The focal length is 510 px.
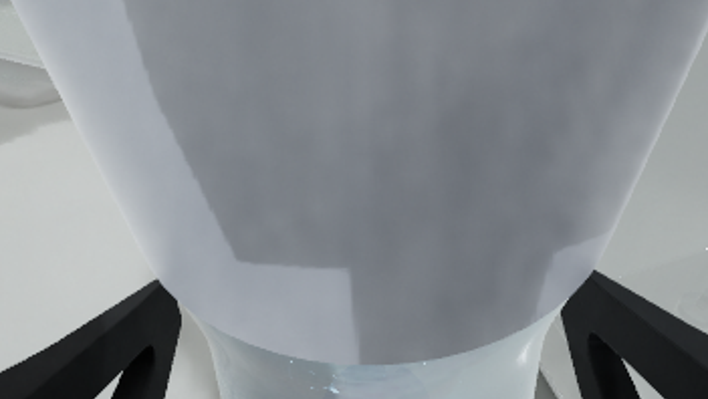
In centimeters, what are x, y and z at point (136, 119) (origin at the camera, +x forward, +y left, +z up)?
(4.3, 1.9, 0.7)

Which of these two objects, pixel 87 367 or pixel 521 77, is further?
pixel 87 367

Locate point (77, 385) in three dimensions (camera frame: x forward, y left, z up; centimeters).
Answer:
(8.1, 4.3, -2.9)

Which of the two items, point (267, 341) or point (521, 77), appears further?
point (267, 341)

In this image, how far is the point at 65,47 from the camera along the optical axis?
0.042 meters

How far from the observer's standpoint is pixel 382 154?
0.130 ft

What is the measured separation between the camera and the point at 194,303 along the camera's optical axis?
0.218ft

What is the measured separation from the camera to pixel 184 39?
0.035 meters

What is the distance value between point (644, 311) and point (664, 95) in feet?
0.166

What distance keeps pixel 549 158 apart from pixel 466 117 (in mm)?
10

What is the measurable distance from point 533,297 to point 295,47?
4.3cm

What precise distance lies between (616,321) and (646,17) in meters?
0.069

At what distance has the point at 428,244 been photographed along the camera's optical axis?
4.8 cm

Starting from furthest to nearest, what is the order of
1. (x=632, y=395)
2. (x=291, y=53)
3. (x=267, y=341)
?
(x=632, y=395) > (x=267, y=341) > (x=291, y=53)

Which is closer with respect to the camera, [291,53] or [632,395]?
[291,53]

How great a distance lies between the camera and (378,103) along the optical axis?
36 millimetres

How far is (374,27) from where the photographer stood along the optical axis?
3.2 cm

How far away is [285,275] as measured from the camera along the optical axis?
52mm

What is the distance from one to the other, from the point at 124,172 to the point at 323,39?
0.030 meters

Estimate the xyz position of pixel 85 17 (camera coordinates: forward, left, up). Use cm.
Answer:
(3.7, 2.0, 1.4)

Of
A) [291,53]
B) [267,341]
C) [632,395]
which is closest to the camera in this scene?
[291,53]

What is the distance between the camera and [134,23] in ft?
0.116

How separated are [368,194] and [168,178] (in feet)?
0.063
